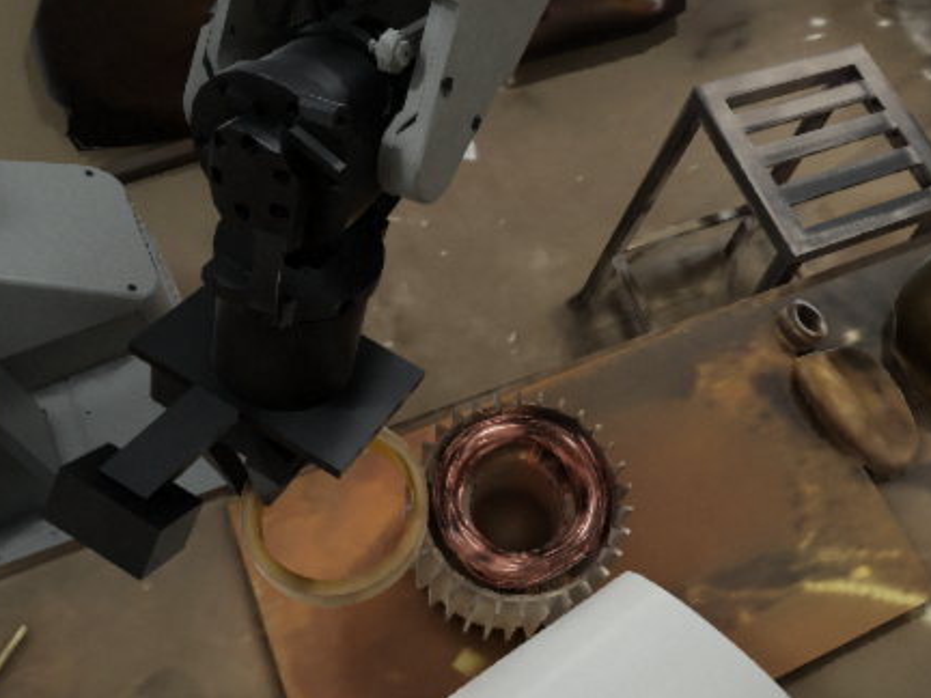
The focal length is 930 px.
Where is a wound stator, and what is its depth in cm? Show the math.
Location: (494, 466)
Endpoints: (513, 630), (532, 403)
Apparent span = √((532 − 513)² + (630 − 403)²) = 228 px
Actual span ≈ 12.7 cm
Distance from the camera = focal length × actual span / apparent span = 930 × 12.7 / 228 = 51.8 cm
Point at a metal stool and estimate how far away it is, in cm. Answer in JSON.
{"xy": [776, 218], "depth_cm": 104.7}
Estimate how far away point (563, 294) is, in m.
1.640
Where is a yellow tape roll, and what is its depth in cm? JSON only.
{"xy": [287, 580], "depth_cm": 41.9}
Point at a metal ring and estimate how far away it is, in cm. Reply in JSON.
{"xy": [789, 322], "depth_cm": 68.7}
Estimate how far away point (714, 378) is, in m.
0.674
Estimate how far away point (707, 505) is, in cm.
62.7
